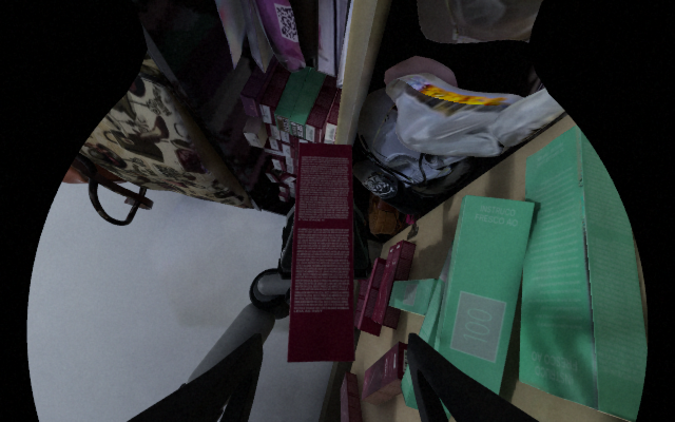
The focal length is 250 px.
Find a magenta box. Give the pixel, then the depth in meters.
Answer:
(404, 256), 0.514 meters

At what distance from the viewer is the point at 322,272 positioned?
0.192 metres

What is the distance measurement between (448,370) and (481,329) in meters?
0.138

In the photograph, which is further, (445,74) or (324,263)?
(445,74)

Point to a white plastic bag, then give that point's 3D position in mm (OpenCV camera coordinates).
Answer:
(422, 93), at (95, -132, 282)

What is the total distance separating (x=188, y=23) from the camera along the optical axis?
1.045 ft

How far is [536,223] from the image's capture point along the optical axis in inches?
7.35

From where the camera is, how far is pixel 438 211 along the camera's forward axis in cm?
46.6

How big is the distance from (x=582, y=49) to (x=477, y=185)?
390mm

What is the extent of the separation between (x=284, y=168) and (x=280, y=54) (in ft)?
1.154

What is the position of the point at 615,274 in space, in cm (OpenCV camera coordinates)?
(15.4, 3.5, 13.9)

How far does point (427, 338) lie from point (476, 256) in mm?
111

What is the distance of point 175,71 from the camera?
1.053 feet

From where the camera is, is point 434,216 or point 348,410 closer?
point 434,216

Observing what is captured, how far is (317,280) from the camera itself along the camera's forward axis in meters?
0.190

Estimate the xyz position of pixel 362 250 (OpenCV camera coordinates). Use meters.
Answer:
(0.024, 0.038, 0.242)

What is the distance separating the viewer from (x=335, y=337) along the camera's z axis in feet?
0.592

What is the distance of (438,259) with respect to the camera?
40.1 centimetres

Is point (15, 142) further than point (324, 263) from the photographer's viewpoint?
No
